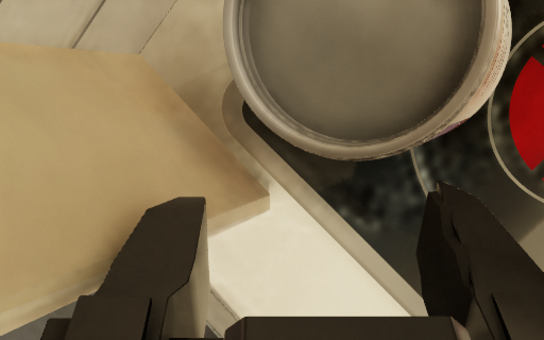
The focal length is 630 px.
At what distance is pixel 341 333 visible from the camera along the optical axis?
0.230ft

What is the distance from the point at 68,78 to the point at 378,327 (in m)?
0.141

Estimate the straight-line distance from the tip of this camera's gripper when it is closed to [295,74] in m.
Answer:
0.036

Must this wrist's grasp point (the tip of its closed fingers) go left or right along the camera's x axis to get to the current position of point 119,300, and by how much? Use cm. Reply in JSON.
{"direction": "left", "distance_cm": 3.6}

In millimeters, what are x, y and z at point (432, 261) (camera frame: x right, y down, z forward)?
(34, 19, 132)

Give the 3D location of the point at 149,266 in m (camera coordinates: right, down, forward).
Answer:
(-0.022, 0.018, 0.115)

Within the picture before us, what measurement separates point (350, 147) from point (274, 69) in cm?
2.9

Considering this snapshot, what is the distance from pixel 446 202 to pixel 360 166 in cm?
7.2

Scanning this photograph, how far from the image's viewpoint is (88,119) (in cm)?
17.4

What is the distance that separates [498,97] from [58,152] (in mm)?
123

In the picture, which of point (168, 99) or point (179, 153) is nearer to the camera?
point (179, 153)

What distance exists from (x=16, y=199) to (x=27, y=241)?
0.012 m

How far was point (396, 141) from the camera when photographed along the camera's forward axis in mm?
139

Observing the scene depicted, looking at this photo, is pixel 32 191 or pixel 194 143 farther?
pixel 194 143

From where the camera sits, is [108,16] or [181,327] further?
[108,16]

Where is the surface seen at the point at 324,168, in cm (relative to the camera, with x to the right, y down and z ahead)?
(1.7, -0.1, 20.6)

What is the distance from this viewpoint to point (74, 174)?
0.151 m

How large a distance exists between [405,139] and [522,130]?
0.061m

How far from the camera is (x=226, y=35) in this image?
152mm

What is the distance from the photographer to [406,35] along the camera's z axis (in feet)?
0.467

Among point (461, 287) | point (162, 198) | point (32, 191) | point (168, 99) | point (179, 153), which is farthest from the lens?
point (168, 99)

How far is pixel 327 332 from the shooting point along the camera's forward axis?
7.0cm

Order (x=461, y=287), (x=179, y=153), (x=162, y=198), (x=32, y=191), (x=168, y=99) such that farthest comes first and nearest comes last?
(x=168, y=99) > (x=179, y=153) > (x=162, y=198) > (x=32, y=191) > (x=461, y=287)

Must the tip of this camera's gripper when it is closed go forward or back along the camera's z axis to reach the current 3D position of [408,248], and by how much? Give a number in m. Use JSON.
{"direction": "forward", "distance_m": 0.055}

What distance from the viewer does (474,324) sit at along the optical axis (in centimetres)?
10.7

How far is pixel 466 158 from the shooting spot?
189 millimetres

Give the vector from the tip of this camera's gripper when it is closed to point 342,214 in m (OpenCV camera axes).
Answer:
(0.013, 0.003, 0.062)
